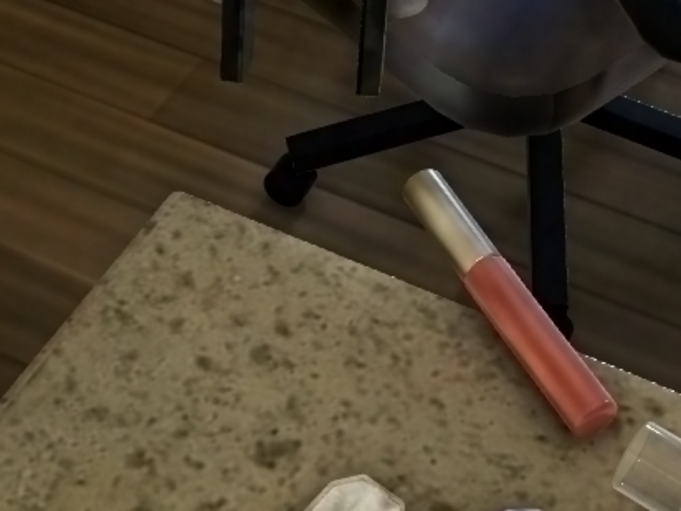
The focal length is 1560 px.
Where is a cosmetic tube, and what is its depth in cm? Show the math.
Location: (500, 285)
Endpoints: (477, 262), (602, 429)
Apparent size = sqrt((602 - 477)^2 + (429 - 262)^2) = 209 px
Physical size ≈ 7.4 cm
Depth = focal length * physical size / apparent size = 1560 * 7.4 / 209 = 55.2 cm
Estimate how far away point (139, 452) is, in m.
0.523
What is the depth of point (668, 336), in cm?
163.1
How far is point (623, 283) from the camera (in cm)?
168.2
